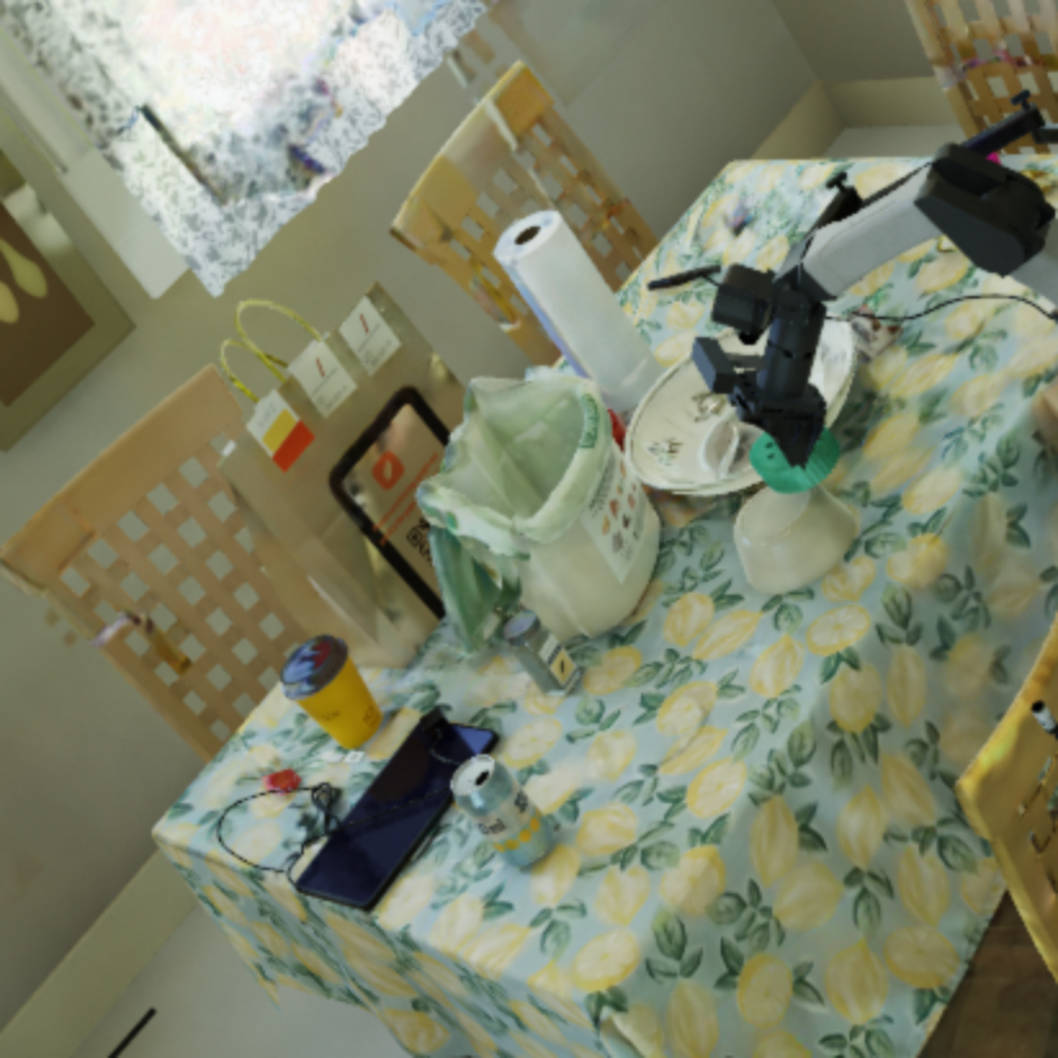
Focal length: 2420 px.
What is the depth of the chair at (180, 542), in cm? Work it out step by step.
Physical size ~ 41.5 cm
Opposite edges: (96, 458), (288, 649)
Size in pixels = sqrt((288 - 96)**2 + (649 - 458)**2) = 271 px
Distance from the camera = focal length * physical size / size in pixels = 2420 * 41.5 / 271 = 370.6 cm
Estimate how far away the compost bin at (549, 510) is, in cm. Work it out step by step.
Physical size ~ 33.0 cm
Opposite edges: (503, 378), (570, 637)
Size in pixels = sqrt((570 - 503)**2 + (637 - 378)**2) = 268 px
Distance from the camera = focal length * physical size / size in pixels = 2420 * 33.0 / 268 = 298.0 cm
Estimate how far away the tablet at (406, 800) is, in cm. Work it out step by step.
Physical size ~ 26.0 cm
Opposite edges: (329, 901), (464, 725)
Size in pixels = sqrt((464 - 329)**2 + (901 - 725)**2) = 222 px
Distance from the camera = focal length * physical size / size in pixels = 2420 * 26.0 / 222 = 283.4 cm
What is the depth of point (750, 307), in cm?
266.4
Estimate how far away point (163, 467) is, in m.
3.609
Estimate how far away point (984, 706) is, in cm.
278.7
